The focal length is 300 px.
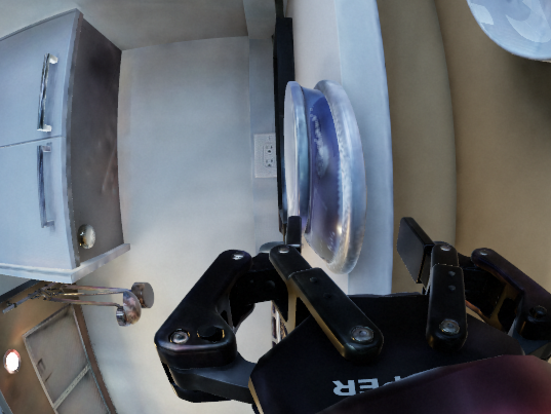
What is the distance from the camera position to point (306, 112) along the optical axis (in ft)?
0.727

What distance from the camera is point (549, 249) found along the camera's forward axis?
181 mm

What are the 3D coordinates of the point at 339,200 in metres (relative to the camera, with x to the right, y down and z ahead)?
(0.039, -0.004, 0.181)

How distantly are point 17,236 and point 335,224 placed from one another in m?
0.754

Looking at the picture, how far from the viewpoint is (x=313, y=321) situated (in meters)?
0.086

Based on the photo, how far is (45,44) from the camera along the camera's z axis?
0.490 meters

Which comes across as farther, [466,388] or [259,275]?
[259,275]

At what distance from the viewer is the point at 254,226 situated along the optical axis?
2.801 feet

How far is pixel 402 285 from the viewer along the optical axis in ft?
1.127

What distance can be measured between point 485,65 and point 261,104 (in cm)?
65.1

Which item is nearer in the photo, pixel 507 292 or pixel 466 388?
pixel 466 388

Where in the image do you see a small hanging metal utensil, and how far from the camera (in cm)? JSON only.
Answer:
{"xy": [121, 320], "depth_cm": 59.3}

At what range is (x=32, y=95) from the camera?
50.3 centimetres

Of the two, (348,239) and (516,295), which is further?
(348,239)

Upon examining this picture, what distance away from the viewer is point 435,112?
0.321 m

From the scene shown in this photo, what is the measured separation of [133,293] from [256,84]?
65.8cm

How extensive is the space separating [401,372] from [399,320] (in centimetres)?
2.1

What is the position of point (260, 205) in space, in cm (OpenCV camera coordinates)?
(-4.4, -0.3, 84.8)
